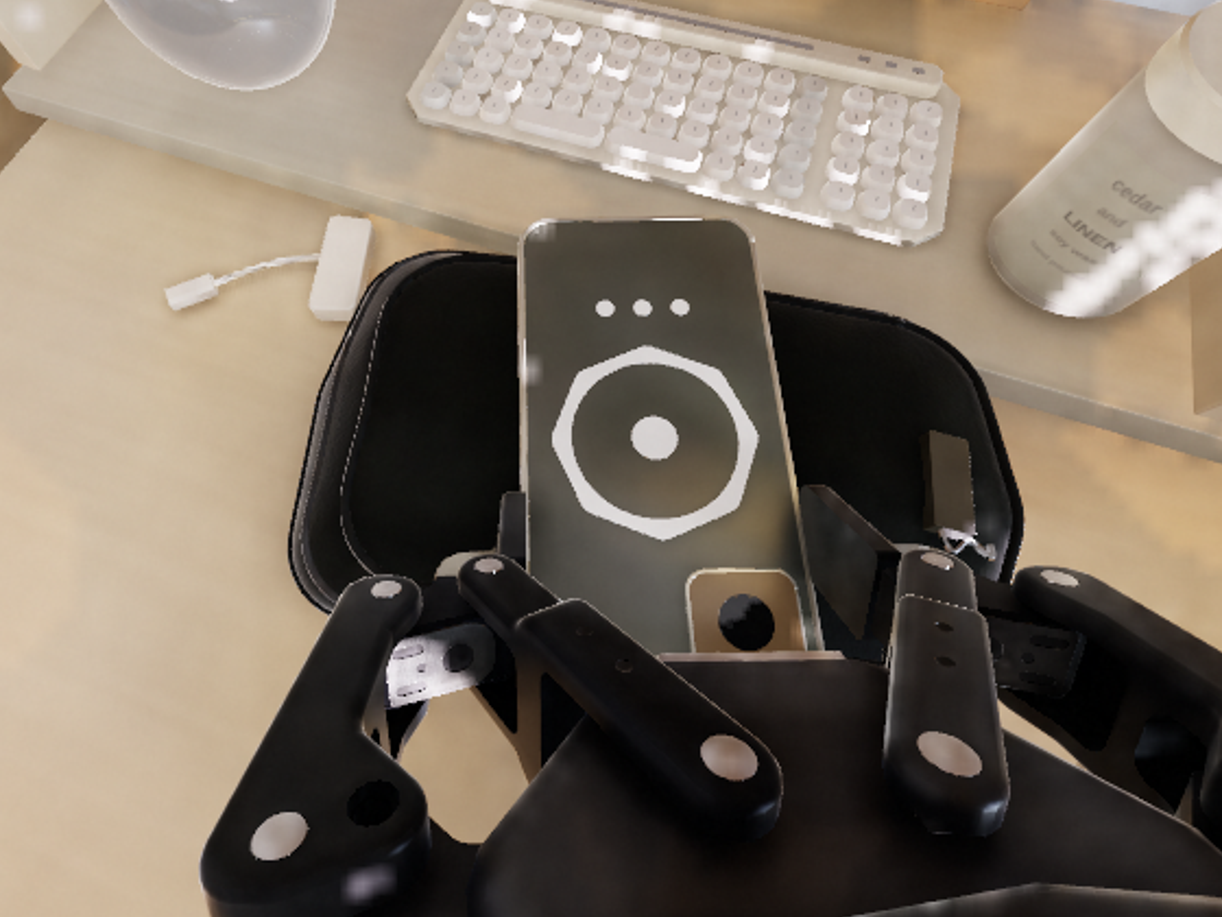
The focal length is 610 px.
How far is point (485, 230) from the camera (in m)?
0.306
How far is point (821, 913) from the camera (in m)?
0.060
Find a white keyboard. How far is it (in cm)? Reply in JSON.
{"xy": [832, 143], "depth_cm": 31.4}
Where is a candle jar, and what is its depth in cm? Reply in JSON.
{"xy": [1079, 210], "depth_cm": 24.3}
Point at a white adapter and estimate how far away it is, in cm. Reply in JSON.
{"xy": [328, 302], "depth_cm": 29.3}
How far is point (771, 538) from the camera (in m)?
0.159
